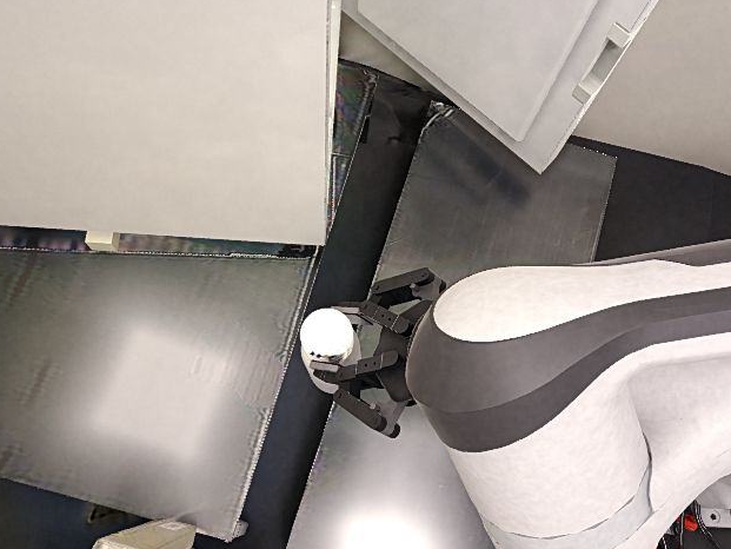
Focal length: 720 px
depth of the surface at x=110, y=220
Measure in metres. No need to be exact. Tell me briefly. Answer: About 0.79 metres from the camera.
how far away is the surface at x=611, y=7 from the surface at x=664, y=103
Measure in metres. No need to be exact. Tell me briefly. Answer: ~0.45 metres
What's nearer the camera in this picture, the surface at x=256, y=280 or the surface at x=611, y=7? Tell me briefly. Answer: I'd say the surface at x=611, y=7.
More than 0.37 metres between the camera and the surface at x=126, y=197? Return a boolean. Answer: True
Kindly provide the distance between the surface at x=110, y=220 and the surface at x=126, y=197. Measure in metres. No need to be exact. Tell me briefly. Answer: Roughly 0.08 metres.
